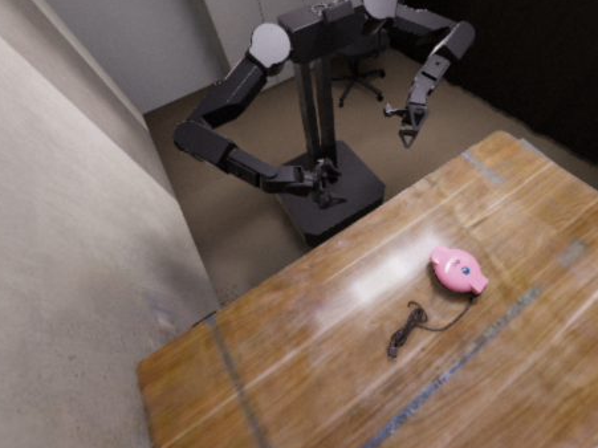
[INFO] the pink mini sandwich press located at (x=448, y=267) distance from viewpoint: 71.9 centimetres
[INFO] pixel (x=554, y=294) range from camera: 70.5 centimetres
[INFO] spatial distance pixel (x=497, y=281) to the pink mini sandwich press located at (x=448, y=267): 17.3 centimetres
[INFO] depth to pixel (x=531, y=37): 160.6 centimetres
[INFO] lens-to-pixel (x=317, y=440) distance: 67.2 centimetres
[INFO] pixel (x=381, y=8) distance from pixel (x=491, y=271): 90.3 centimetres
